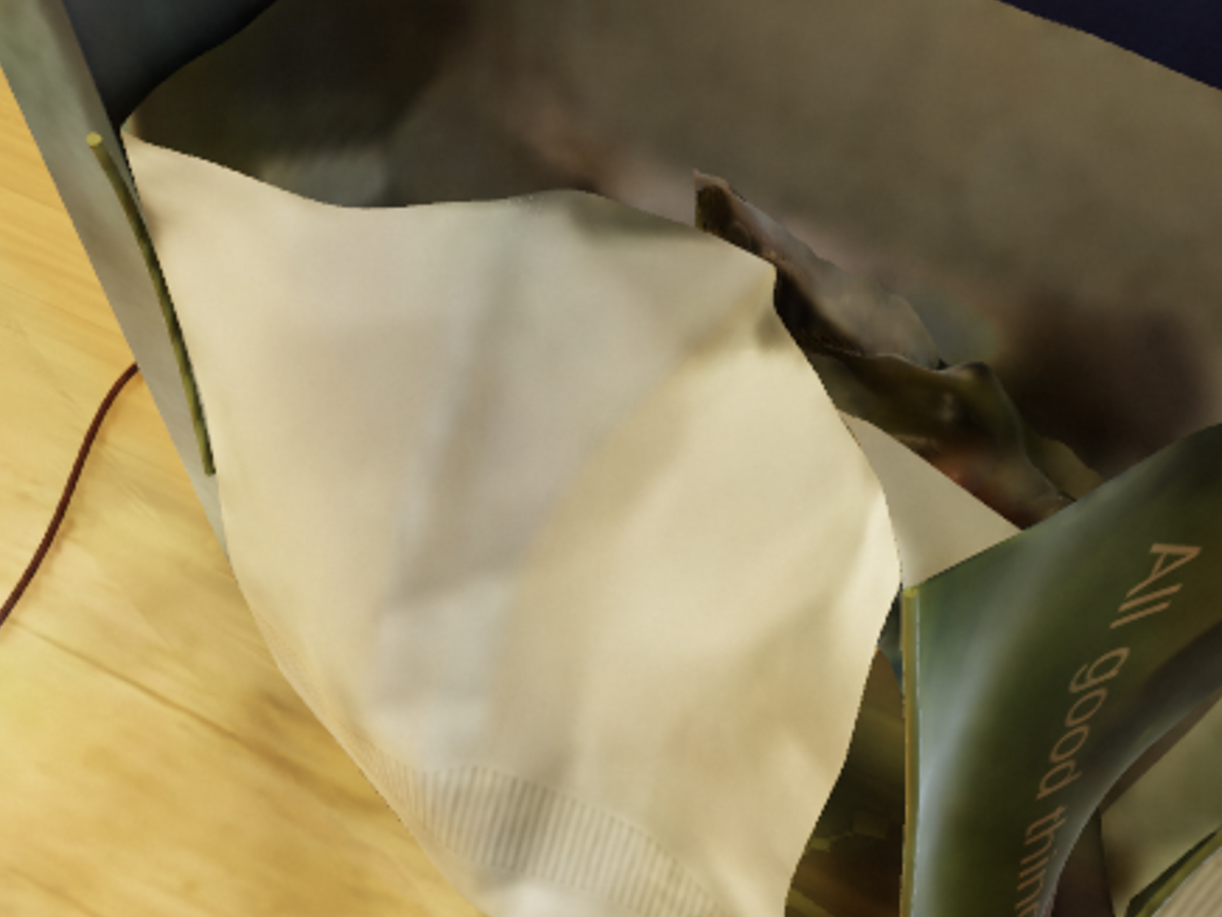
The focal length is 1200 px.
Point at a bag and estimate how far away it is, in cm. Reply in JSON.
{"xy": [682, 329], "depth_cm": 50.9}
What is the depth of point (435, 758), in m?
0.640
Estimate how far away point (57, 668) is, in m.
0.832
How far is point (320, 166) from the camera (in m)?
0.632
